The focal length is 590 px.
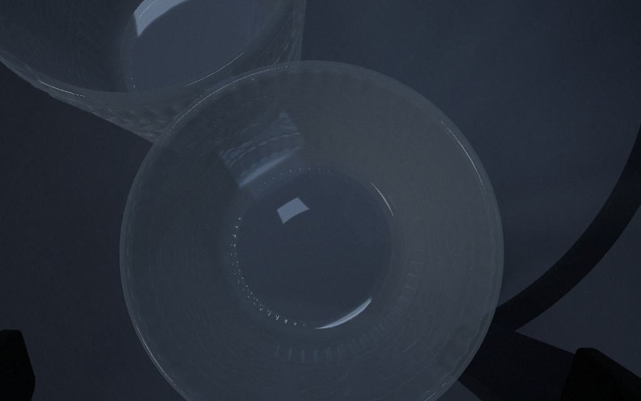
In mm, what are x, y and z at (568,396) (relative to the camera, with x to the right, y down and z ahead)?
(45, 36, 108)

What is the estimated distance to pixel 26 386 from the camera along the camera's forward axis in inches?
4.20

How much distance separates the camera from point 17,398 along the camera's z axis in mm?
103

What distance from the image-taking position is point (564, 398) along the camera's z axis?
110 mm

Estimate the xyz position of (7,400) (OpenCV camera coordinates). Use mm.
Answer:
(-53, 34, 100)

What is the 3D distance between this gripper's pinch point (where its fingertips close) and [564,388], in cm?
4.9

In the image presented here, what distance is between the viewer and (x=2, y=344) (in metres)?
0.097

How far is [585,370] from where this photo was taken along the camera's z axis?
0.102m

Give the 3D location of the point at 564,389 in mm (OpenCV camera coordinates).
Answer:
(45, 35, 110)

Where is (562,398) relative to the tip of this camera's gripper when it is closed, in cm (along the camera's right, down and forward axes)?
(4.9, 0.7, 0.3)

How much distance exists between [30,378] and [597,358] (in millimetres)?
100

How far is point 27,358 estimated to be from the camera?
0.350 feet

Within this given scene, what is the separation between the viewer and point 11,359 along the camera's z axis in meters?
0.101

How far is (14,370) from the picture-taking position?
102 mm

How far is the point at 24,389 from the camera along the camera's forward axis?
0.106 m

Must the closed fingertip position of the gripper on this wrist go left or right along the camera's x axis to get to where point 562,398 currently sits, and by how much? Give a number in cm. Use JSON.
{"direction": "right", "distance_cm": 4.9}
